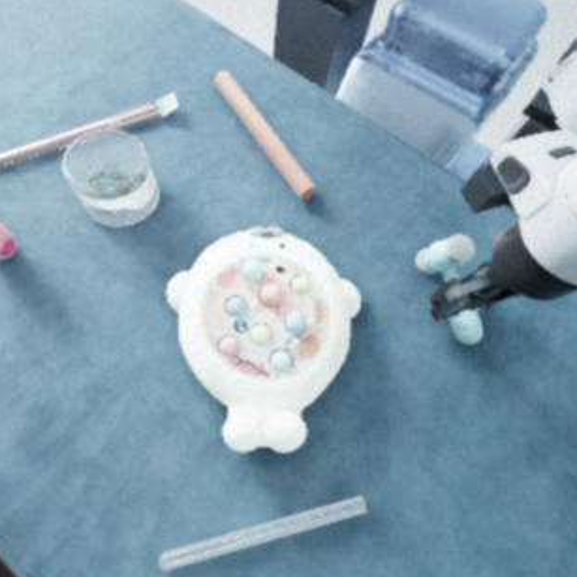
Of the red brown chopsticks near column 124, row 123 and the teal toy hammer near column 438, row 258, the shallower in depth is the teal toy hammer.
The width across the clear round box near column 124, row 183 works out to 9 centimetres.
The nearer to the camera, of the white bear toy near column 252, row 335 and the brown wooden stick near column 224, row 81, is the white bear toy.
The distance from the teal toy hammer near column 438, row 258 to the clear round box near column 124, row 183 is 37 centimetres.
